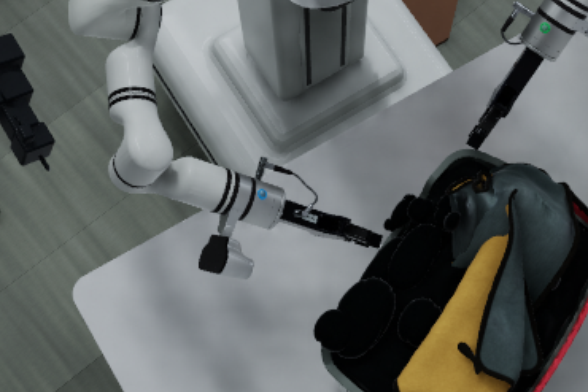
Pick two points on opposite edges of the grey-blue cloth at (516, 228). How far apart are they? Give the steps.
Real size: about 18.5 cm
Endpoints: (446, 189), (571, 259)
Size in the image = sqrt((571 - 446)^2 + (259 - 189)^2) = 143 px
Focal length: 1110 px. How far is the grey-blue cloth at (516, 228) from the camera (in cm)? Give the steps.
Distance = focal length * real size / size in the image = 1110 * 18.5 / 143 = 143.6 cm
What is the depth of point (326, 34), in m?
1.980
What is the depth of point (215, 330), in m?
1.618
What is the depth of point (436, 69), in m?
2.224
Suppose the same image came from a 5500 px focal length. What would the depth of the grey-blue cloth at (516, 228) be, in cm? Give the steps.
Distance = focal length * real size / size in the image = 5500 * 18.5 / 143 = 711.5 cm
